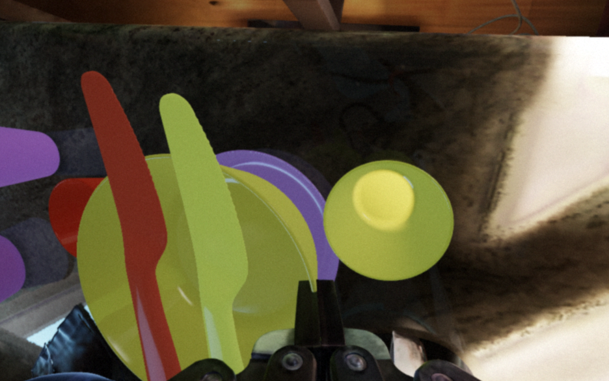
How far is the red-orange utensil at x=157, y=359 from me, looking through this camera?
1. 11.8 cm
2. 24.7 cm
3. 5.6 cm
1
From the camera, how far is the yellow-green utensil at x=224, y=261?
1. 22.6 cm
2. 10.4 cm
2
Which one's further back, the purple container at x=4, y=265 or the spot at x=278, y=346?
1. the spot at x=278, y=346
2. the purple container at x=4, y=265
2
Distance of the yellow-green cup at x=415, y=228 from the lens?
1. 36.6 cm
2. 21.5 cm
2
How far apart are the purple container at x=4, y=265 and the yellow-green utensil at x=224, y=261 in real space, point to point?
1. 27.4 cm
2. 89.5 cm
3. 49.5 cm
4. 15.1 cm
3
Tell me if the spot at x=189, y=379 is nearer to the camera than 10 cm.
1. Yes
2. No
1
